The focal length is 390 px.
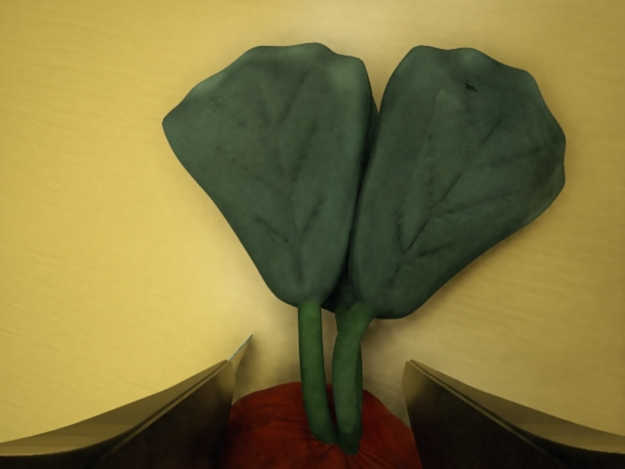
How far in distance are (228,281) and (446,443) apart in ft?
0.327

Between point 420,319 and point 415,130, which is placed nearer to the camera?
point 415,130

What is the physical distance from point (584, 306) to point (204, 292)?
139 millimetres

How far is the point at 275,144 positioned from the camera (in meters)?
0.117

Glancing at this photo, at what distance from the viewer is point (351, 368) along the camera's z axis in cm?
10.8

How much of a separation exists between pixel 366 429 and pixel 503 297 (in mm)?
65

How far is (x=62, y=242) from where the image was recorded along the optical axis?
175 mm

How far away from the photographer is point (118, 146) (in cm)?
16.3

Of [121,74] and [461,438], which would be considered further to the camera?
[121,74]

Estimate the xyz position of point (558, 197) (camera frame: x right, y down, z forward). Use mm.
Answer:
(81, -12, 129)

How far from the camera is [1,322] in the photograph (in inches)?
7.44

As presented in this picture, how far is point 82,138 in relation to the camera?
0.166m

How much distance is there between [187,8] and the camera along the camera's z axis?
149 millimetres

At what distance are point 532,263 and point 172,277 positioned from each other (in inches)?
5.43

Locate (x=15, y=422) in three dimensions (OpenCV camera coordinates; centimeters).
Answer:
(-14.8, 9.4, 19.5)

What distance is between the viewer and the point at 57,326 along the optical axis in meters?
0.182

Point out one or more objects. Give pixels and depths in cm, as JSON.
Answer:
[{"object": "red radish", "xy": [303, 111], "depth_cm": 11.4}]
